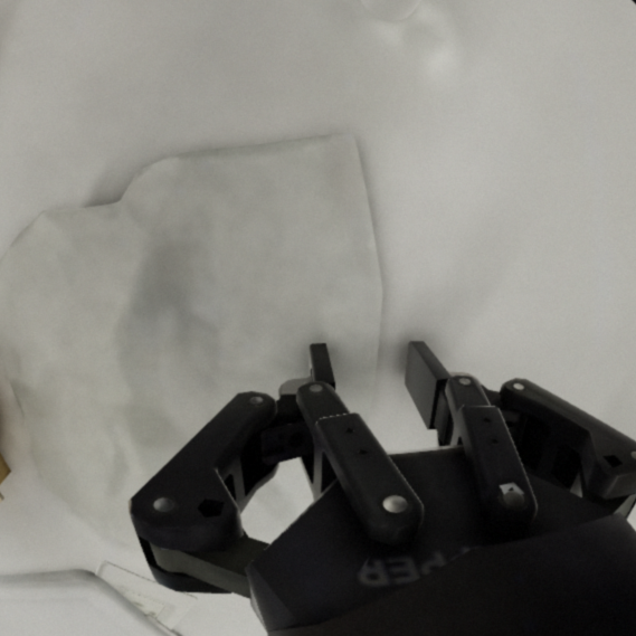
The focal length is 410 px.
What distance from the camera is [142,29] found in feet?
0.408

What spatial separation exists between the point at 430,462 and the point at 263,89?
0.456 ft

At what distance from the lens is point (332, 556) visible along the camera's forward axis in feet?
0.220

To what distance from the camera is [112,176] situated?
143 millimetres

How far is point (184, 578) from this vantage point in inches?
2.96

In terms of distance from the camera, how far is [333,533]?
73mm

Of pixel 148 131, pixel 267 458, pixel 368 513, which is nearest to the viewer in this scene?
pixel 368 513

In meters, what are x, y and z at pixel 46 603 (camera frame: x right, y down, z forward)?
(-0.226, 0.245, 0.230)

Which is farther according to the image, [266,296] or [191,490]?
[266,296]

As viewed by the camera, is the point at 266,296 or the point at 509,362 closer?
the point at 266,296

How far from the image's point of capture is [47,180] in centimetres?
14.0

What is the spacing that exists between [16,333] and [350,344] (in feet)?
0.521

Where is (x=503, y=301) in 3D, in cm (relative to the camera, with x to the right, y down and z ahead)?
(8.5, -0.8, 17.3)

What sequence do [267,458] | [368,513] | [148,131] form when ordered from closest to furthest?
[368,513] < [267,458] < [148,131]

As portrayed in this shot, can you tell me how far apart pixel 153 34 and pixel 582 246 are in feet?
0.695

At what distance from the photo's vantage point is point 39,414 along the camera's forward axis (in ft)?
0.568

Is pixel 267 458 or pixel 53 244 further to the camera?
pixel 53 244

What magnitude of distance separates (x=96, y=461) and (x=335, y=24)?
235 millimetres

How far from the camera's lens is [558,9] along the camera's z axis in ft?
0.423

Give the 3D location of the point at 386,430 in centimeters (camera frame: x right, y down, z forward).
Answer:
(3.3, 5.4, 19.1)

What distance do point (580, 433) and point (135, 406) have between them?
7.06 inches

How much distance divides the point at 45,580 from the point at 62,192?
28.1 centimetres

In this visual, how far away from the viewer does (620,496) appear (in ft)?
0.265
